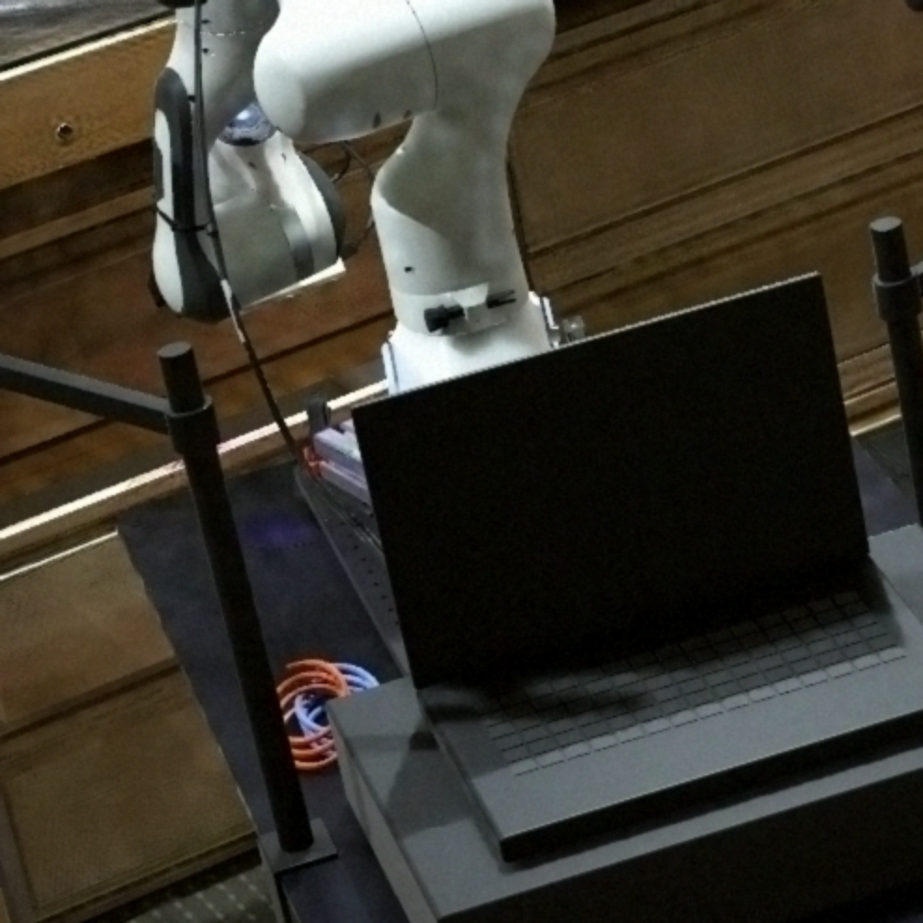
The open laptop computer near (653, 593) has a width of 0.36 m.
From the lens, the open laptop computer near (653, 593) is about 3.42 m away.
